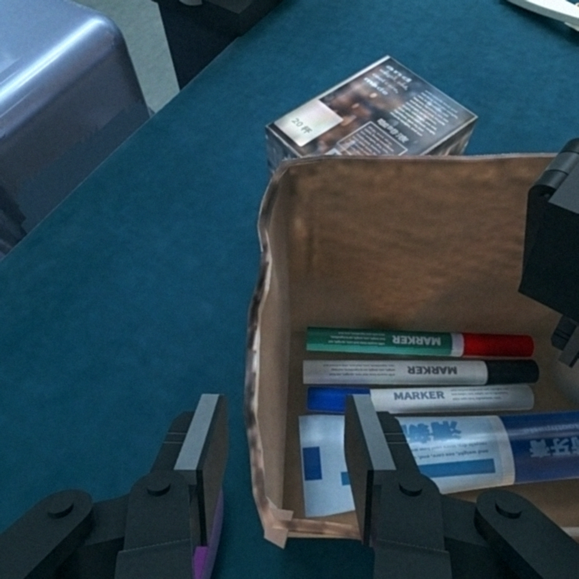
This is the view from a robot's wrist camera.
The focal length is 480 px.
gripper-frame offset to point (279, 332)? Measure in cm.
Left 0.3 cm / up 0.3 cm / forward 6.8 cm.

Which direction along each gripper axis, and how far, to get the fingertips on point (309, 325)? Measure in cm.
Right 1.4 cm / down 3.4 cm / forward 17.1 cm.

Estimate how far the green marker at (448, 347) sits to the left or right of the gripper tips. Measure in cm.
Right 10.1 cm.

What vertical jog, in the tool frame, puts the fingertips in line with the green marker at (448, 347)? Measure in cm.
Down 4.3 cm.

